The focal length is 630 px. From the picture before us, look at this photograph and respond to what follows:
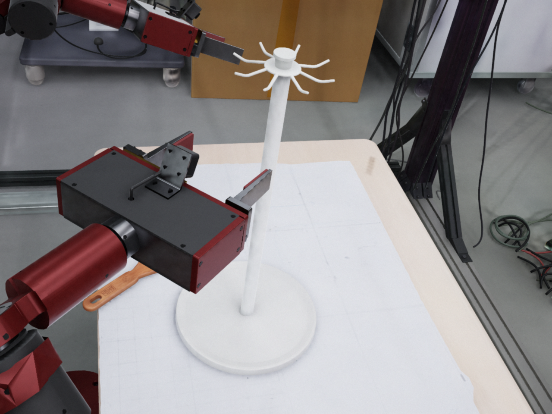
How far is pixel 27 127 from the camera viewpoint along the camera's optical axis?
236.6cm

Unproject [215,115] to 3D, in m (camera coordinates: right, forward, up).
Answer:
(-0.244, 2.565, 0.371)

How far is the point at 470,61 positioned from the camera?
197.5 cm

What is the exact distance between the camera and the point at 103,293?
941 mm

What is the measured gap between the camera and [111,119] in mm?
2467

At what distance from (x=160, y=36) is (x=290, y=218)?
1.317 feet

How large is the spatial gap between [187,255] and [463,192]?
77.78 inches

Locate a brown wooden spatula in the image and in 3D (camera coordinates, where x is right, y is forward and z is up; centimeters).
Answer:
[132,277], at (-22.0, 97.1, -10.8)

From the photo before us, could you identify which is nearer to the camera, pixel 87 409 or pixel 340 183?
pixel 87 409

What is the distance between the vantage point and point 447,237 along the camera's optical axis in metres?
2.063

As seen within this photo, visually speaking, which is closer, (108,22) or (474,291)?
(108,22)

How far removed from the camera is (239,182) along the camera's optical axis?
119.5 cm

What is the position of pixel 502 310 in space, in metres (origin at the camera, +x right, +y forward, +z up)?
(0.680, 1.904, -0.310)

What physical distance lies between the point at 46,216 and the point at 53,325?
1.472 ft

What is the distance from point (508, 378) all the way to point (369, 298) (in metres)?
0.234

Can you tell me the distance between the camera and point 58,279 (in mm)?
474

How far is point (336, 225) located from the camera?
1130 millimetres

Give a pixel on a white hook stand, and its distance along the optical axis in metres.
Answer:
(246,299), 0.911 metres

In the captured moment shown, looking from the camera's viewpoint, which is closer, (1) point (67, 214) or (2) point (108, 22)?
(1) point (67, 214)
